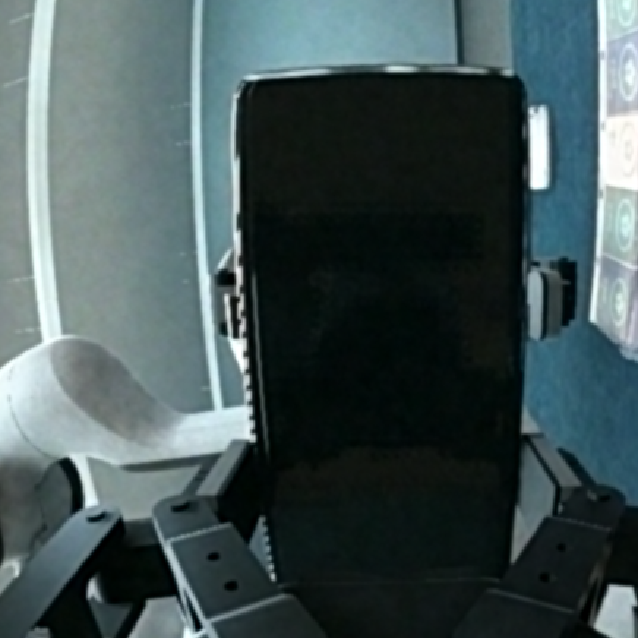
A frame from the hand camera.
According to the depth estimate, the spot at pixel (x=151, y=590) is 10.1 cm from the camera.
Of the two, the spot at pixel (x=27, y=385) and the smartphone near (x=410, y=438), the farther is the spot at pixel (x=27, y=385).
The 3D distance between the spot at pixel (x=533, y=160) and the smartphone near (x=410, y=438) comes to 65.6 cm.
